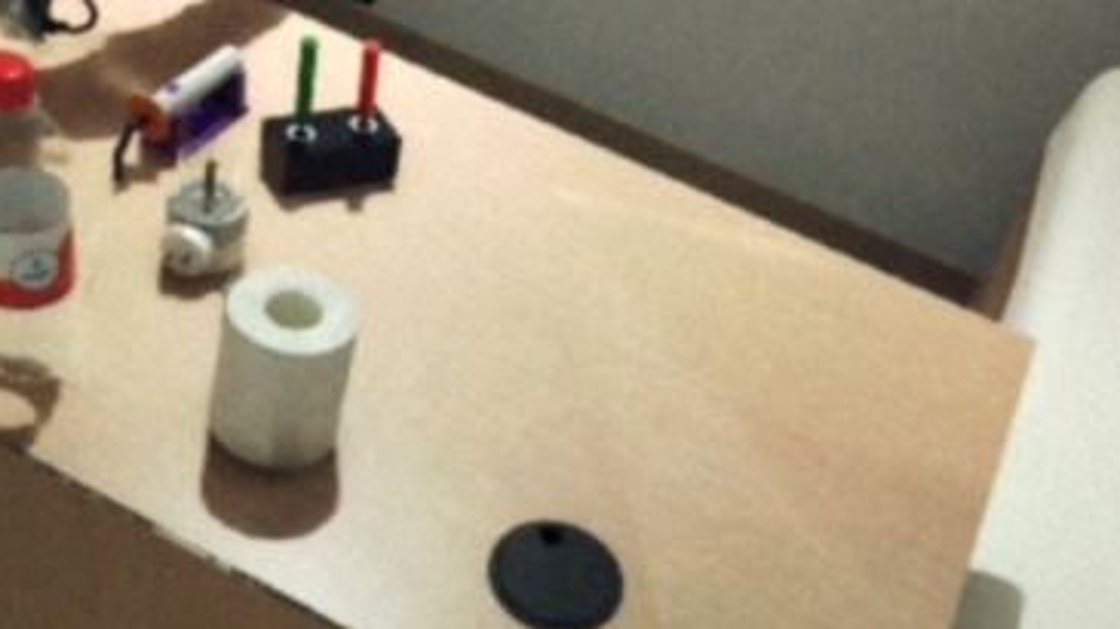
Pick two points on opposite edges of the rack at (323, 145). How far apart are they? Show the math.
True span ≈ 11.2 cm
Opposite edges: (257, 159), (401, 140)
Span in the image = √((401 − 257)² + (159 − 140)²) = 145 px
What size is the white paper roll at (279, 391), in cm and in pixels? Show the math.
True span ≈ 12.0 cm
Opposite edges: (269, 466), (296, 270)
Span in the image = √((296 − 269)² + (466 − 270)²) = 198 px
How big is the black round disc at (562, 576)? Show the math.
True span ≈ 7.0 cm
Opposite edges: (500, 576), (613, 576)
Span in the image = 613 − 500 = 113 px
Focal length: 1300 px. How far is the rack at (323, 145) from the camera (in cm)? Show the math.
Depth = focal length × true span / span in the image = 1300 × 11.2 / 145 = 100.4 cm
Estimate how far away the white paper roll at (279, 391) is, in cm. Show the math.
Depth = focal length × true span / span in the image = 1300 × 12.0 / 198 = 78.8 cm
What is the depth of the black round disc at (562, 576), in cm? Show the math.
Depth = focal length × true span / span in the image = 1300 × 7.0 / 113 = 80.5 cm
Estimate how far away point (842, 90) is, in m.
2.205
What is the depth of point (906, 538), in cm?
85.9
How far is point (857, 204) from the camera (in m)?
2.317
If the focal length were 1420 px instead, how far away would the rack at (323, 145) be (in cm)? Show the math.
Depth = focal length × true span / span in the image = 1420 × 11.2 / 145 = 109.7 cm
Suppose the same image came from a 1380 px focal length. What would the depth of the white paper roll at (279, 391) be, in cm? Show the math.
Depth = focal length × true span / span in the image = 1380 × 12.0 / 198 = 83.6 cm
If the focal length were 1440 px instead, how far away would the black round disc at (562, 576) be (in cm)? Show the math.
Depth = focal length × true span / span in the image = 1440 × 7.0 / 113 = 89.2 cm
